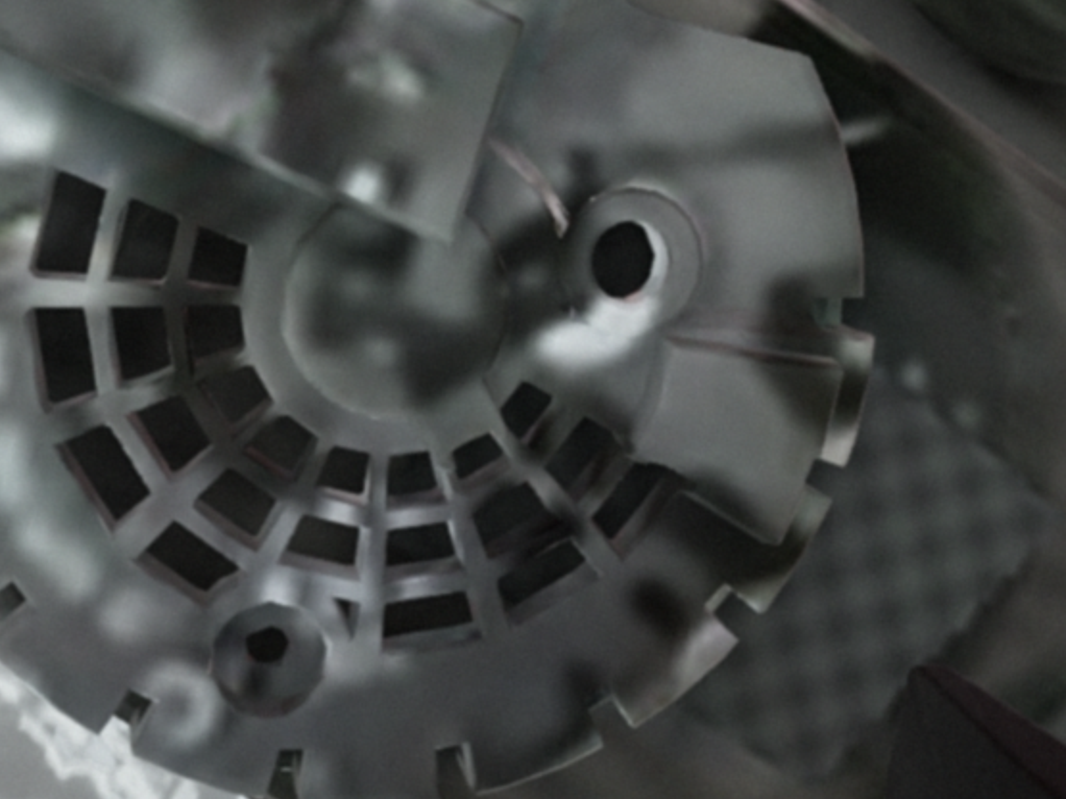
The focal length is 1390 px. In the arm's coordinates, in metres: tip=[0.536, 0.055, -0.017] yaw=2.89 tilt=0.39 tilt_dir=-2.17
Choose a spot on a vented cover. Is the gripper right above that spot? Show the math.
Vented cover: at (385, 60)
Where the gripper would land: (333, 584)
Error right in the image ≈ 0.003 m
Error up in the image ≈ 0.054 m
Image right, in the arm's axes = (cos(yaw), sin(yaw)) = (cos(2.89), sin(2.89)) = (-0.969, 0.249)
Image up, in the arm's axes = (-sin(yaw), cos(yaw)) = (-0.249, -0.969)
Move = error right · image right + error up · image up = 0.003 · (-0.969, 0.249) + 0.054 · (-0.249, -0.969) = (-0.016, -0.052) m
Goal = tip + move = (0.536, 0.055) + (-0.016, -0.052) = (0.520, 0.003) m
Distance to move = √((-0.016)² + (-0.052)²) = 0.054 m
Lined up (within 0.02 m)? 0.054 ≥ 0.02, so no
